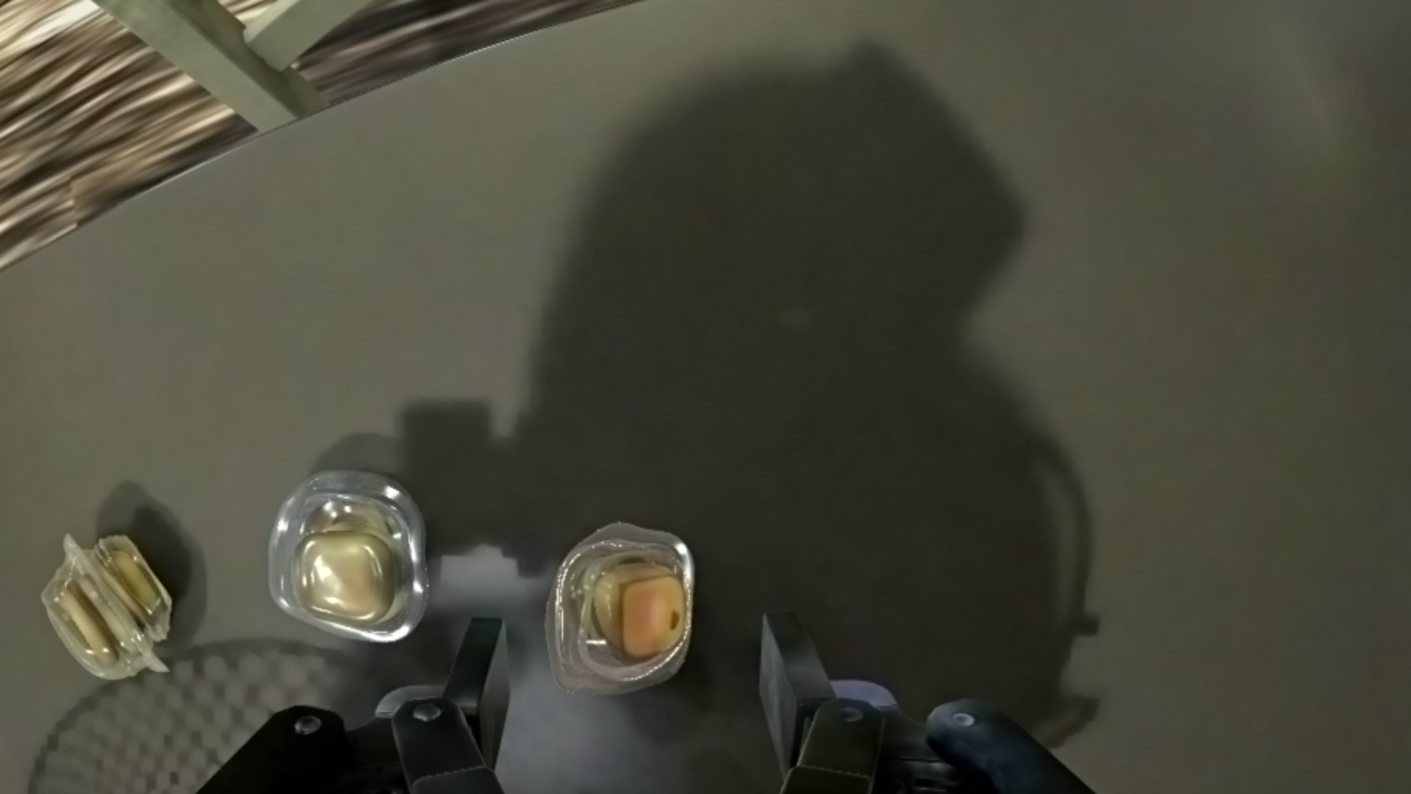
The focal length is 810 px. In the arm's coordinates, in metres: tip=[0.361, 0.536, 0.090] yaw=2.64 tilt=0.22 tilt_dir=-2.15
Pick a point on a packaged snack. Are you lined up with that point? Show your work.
Packaged snack: at (341, 565)
Going straight down, the gripper lands at: (632, 634)
Error right in the image: about -0.070 m
Error up in the image: about 0.015 m
Image right, in the arm's axes = (cos(yaw), sin(yaw)) = (cos(2.64), sin(2.64)) = (-0.877, 0.481)
Image up, in the arm's axes = (-sin(yaw), cos(yaw)) = (-0.481, -0.877)
Move = error right * image right + error up * image up = -0.070 * (-0.877, 0.481) + 0.015 * (-0.481, -0.877) = (0.054, -0.047) m
New position = tip + move = (0.361, 0.536) + (0.054, -0.047) = (0.415, 0.489) m
Length of the move = sqrt(0.054^2 + (-0.047)^2) = 0.072 m
Lined up (within 0.02 m)? 0.072 >= 0.02, so no
